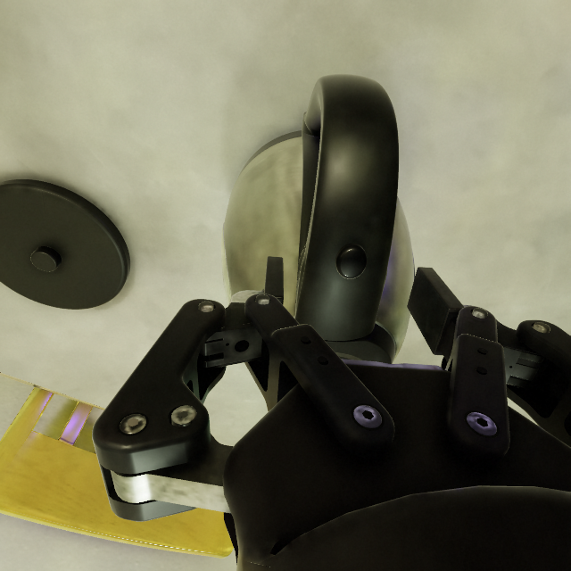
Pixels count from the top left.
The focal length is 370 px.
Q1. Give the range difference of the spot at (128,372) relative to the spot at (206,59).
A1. 251 mm.

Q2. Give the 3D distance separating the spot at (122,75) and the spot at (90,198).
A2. 126 mm.

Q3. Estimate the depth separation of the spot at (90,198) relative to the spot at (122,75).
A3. 69 mm.

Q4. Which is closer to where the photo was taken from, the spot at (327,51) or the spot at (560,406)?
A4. The spot at (560,406).

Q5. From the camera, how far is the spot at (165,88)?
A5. 308 mm.

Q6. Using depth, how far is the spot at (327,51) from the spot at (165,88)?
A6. 136 mm.

